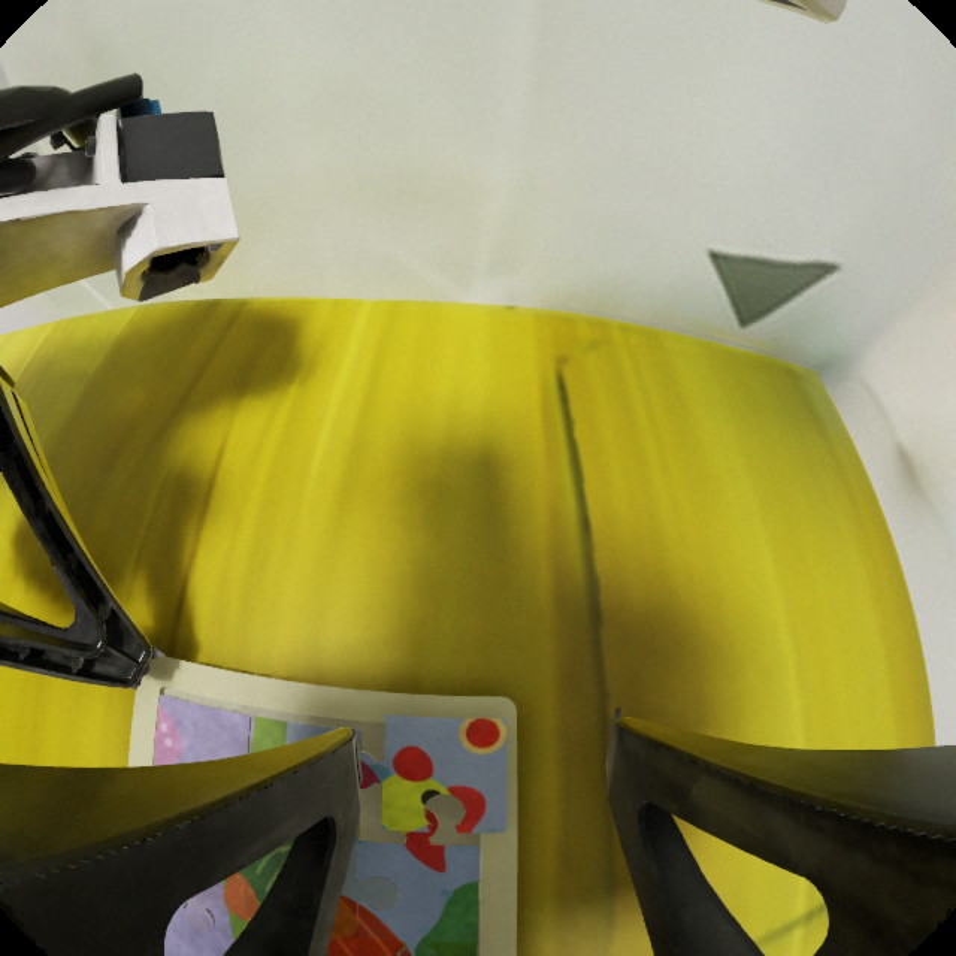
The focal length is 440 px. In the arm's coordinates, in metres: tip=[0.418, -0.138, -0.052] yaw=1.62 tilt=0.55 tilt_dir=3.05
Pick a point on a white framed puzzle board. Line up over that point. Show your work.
White framed puzzle board: at (493, 885)
Going straight down, the gripper lands at: (474, 750)
Offset right in the image ≈ 0.004 m
Offset up in the image ≈ -0.038 m
Image right, in the arm's axes = (cos(yaw), sin(yaw)) = (cos(1.62), sin(1.62)) = (-0.049, 0.999)
Image up, in the arm's axes = (-sin(yaw), cos(yaw)) = (-0.999, -0.049)
Move = offset right * image right + offset up * image up = 0.004 * (-0.049, 0.999) + (-0.038) * (-0.999, -0.049) = (0.038, 0.006) m
Goal = tip + move = (0.418, -0.138) + (0.038, 0.006) = (0.456, -0.132) m
Length of the move = sqrt(0.038^2 + 0.006^2) = 0.038 m
Lined up before the move (within 0.02 m)? 0.038 >= 0.02, so no
